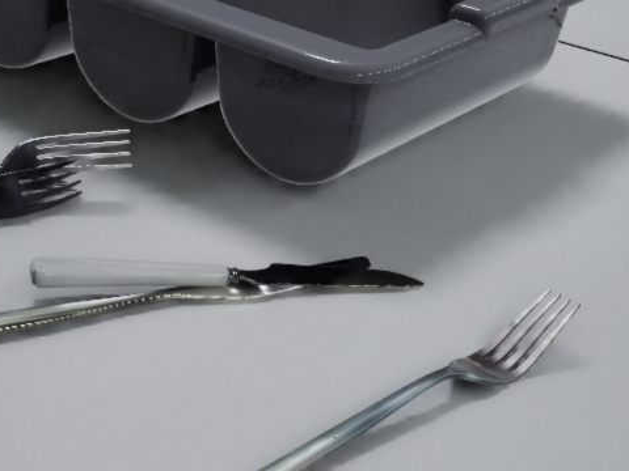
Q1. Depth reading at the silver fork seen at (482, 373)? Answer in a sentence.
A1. The camera depth at the silver fork seen at (482, 373) is 56.5 centimetres.

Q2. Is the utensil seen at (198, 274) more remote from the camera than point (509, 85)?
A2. no

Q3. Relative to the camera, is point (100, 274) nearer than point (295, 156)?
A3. yes

